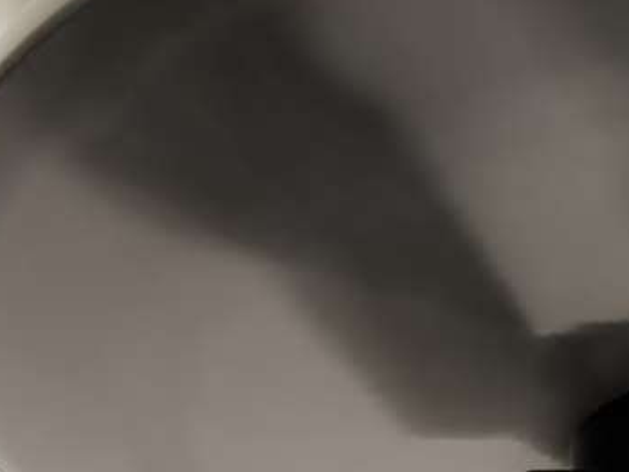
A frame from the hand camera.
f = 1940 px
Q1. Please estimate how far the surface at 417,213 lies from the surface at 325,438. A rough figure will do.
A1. 4 centimeters

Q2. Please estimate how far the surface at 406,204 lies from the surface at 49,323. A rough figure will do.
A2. 4 centimeters

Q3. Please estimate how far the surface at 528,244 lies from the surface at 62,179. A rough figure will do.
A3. 4 centimeters

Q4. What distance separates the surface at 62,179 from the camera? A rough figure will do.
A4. 15 centimeters

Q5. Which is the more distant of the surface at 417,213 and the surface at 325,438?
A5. the surface at 325,438

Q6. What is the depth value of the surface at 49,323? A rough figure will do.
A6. 16 centimeters

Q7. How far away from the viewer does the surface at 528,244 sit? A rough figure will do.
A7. 15 centimeters

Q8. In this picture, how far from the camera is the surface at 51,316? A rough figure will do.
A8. 16 centimeters

